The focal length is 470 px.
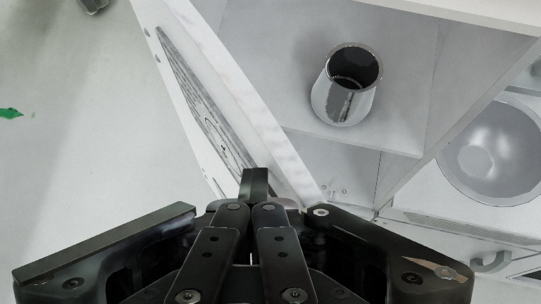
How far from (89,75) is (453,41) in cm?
97.6

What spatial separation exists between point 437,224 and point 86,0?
1009mm

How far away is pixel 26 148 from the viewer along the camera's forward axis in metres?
1.127

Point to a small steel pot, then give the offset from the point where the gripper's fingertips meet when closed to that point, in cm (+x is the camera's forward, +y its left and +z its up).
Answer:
[338, 81], offset (28.4, -7.9, 9.2)

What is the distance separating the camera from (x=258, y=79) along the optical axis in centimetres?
50.0

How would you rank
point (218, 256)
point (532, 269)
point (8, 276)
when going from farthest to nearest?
point (8, 276) → point (532, 269) → point (218, 256)

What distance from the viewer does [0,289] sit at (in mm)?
1021

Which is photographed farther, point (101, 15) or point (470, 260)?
point (101, 15)

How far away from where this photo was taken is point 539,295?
102.8 cm

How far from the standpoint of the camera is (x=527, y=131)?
669 millimetres

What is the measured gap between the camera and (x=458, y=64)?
42.2 centimetres

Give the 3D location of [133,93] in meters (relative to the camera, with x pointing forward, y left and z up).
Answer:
(1.177, 0.343, 0.147)

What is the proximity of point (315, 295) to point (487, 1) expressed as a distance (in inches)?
8.94

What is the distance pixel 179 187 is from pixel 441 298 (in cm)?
101.1

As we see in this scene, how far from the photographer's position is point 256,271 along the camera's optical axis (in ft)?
0.442

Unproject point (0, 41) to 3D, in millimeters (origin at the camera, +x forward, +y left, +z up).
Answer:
(1221, 701, 288)

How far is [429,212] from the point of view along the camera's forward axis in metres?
0.610

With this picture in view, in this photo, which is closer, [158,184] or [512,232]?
[512,232]
